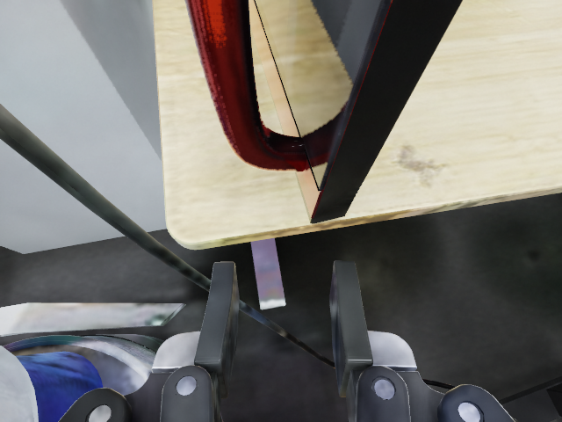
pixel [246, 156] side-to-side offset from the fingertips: left by 2 cm
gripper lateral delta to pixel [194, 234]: left by 6 cm
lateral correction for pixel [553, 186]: right
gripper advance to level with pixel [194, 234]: 11 cm
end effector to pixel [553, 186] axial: 14 cm
